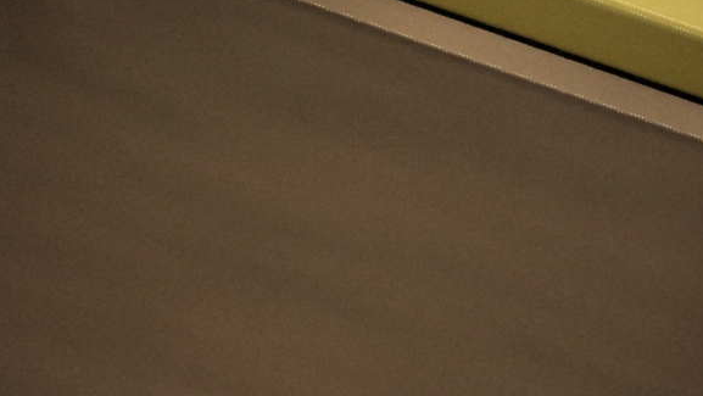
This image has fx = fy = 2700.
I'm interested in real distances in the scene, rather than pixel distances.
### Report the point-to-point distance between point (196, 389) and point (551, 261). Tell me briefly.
Just about 5.5 cm.

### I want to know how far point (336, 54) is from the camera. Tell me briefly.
Depth: 29.4 cm.

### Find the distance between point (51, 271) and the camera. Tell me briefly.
Maybe 33.0 cm.

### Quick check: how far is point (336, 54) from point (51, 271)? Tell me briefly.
Estimated: 5.6 cm.

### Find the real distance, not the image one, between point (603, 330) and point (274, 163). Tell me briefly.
I'd say 4.2 cm.

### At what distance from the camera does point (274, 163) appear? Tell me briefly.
About 30.7 cm.

